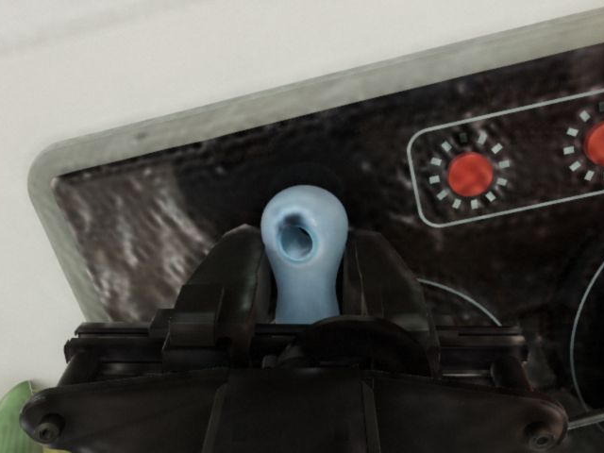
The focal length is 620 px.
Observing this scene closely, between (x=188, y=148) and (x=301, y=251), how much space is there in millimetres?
41

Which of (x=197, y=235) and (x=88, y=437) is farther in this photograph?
(x=197, y=235)

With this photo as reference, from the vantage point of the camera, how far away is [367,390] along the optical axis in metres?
0.110

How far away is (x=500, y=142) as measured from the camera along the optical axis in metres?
0.164

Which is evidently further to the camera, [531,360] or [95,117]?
[531,360]

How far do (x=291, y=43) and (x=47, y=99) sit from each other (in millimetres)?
67

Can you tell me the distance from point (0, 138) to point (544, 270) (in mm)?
158

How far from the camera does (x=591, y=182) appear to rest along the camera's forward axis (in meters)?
0.167

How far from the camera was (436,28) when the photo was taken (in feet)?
0.515

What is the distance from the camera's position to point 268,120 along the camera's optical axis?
163 millimetres

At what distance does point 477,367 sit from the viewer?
0.441ft

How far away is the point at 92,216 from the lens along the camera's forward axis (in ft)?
0.579

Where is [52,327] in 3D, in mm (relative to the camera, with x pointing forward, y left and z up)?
(197, 78, -31)

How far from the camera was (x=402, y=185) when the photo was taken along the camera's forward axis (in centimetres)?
17.0

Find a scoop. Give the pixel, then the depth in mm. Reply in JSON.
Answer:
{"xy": [302, 278], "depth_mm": 159}

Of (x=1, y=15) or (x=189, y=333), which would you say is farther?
(x=1, y=15)

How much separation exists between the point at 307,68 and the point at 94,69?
5.6 cm

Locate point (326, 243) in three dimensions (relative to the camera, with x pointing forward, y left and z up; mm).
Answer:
(156, -6, -4)
